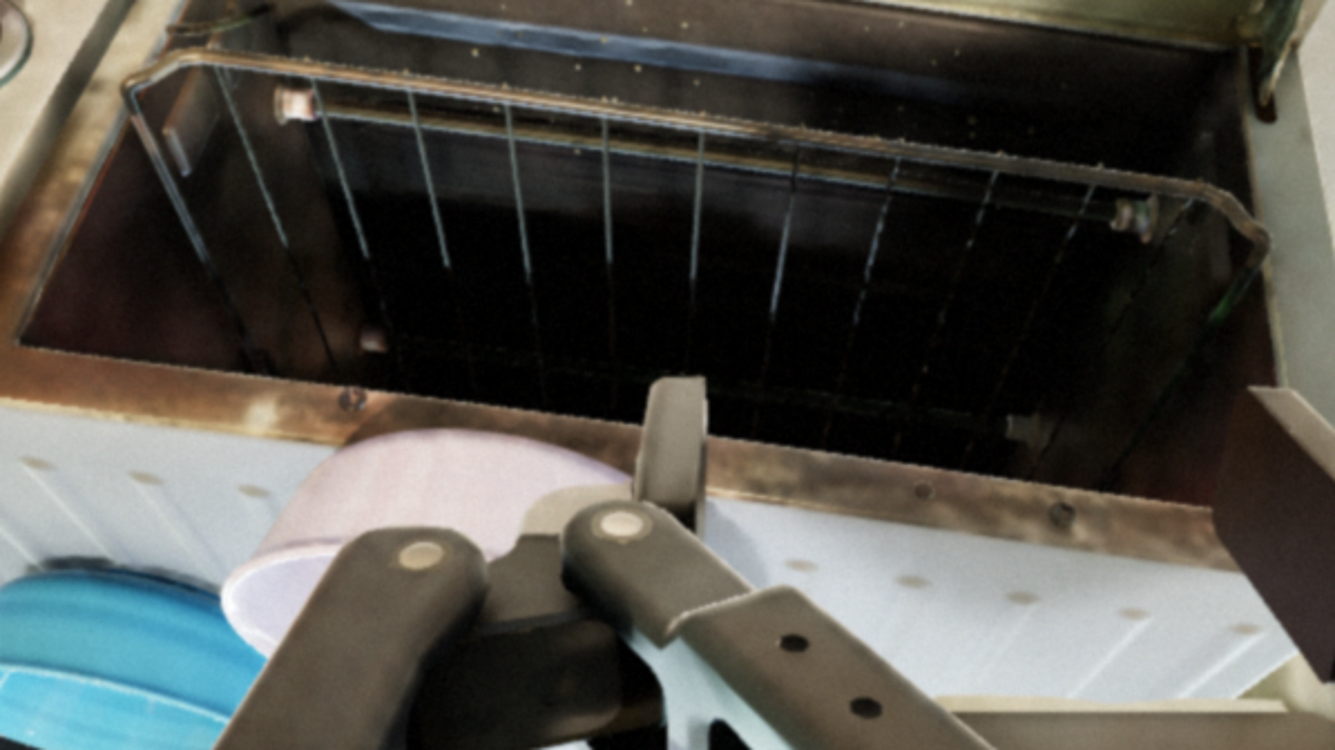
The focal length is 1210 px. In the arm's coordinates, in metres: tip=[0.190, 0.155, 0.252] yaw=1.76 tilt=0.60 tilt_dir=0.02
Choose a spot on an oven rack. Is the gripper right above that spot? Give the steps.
Oven rack: pixel (465, 88)
Where the gripper would land: above the image
Offset right in the image ≈ -0.120 m
Offset up in the image ≈ -0.085 m
Image right, in the arm's axes = (cos(yaw), sin(yaw)) = (cos(1.76), sin(1.76)) = (-0.188, 0.982)
Image up, in the arm's axes = (-sin(yaw), cos(yaw)) = (-0.982, -0.188)
Move = offset right × image right + offset up × image up = -0.120 × (-0.188, 0.982) + (-0.085) × (-0.982, -0.188) = (0.106, -0.102) m
Target = tip + move = (0.190, 0.155) + (0.106, -0.102) = (0.296, 0.053) m
Length of the move = √(0.106² + (-0.102)²) = 0.147 m
Lined up (within 0.02 m)? 0.147 ≥ 0.02, so no
